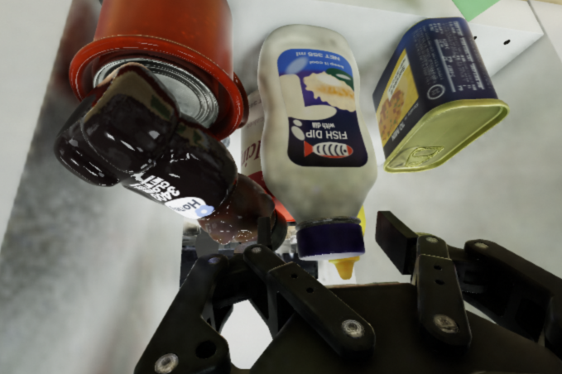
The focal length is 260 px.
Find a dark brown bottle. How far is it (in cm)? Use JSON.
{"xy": [93, 143], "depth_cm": 10.4}
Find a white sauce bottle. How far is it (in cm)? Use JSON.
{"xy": [315, 144], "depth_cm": 16.1}
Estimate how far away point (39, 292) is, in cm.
11.7
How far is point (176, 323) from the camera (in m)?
0.079
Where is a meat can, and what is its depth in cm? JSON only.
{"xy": [432, 106], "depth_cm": 17.4}
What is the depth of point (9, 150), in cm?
10.9
